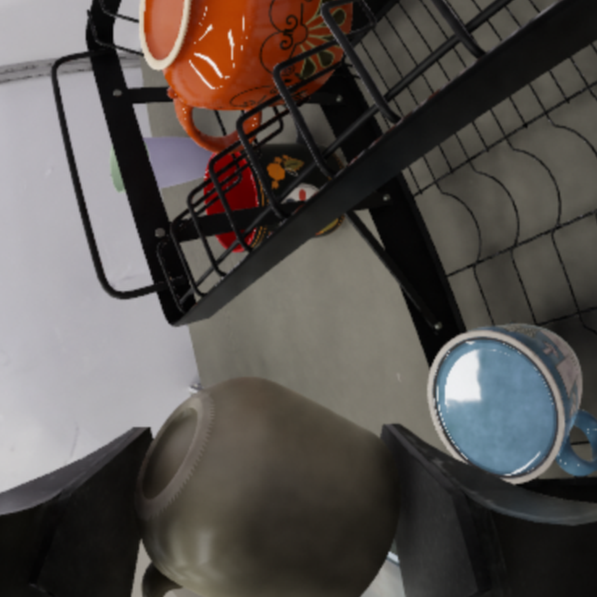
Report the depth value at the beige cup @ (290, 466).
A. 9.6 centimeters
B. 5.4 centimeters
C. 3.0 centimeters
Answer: A
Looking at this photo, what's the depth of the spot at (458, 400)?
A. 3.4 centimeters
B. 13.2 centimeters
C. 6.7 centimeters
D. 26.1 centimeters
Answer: D
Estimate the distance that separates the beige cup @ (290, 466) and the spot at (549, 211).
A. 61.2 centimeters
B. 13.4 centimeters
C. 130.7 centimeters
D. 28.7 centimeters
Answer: D
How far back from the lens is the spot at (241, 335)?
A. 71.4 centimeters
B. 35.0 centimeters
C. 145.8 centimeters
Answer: A
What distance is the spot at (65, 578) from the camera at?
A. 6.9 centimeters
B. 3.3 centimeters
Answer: A
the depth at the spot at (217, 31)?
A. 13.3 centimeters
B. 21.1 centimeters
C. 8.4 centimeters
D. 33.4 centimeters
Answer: A
